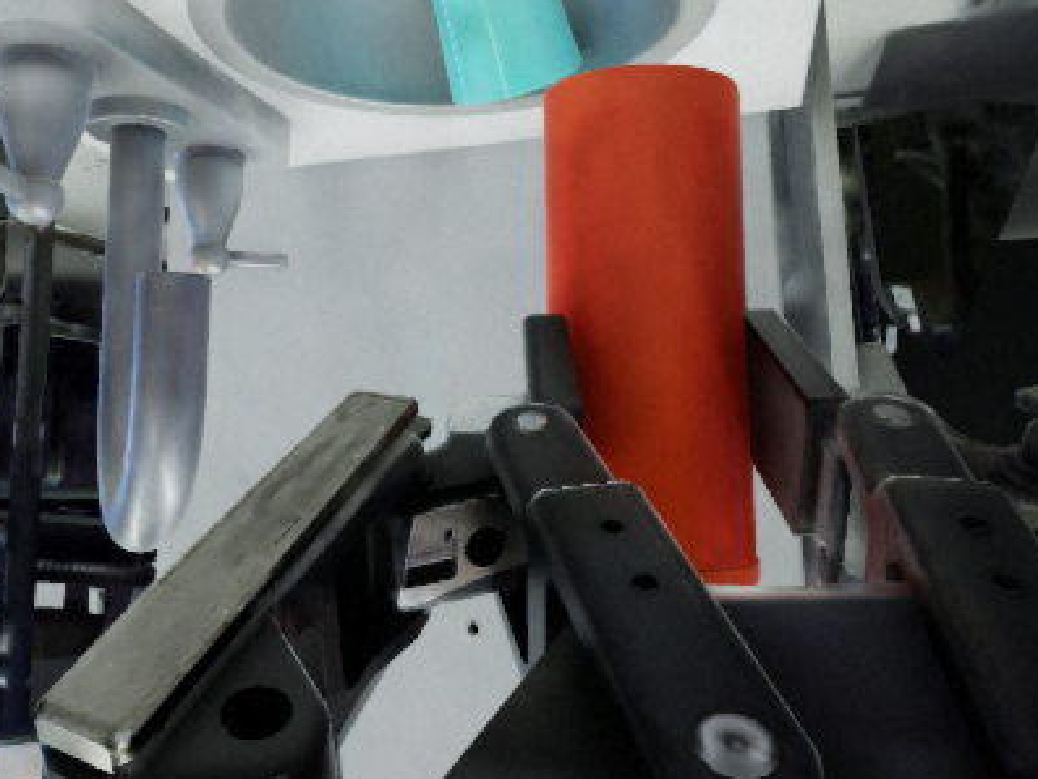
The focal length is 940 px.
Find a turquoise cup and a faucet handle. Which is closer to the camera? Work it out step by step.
Turquoise cup: pixel (503, 32), depth ~ 31.7 cm
Faucet handle: pixel (40, 74), depth ~ 28.2 cm
Depths: 28.2 < 31.7
Closer: faucet handle
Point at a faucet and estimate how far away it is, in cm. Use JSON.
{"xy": [155, 495], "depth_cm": 24.9}
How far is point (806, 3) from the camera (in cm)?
29.8
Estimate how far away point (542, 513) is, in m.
0.098
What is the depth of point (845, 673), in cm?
8.3
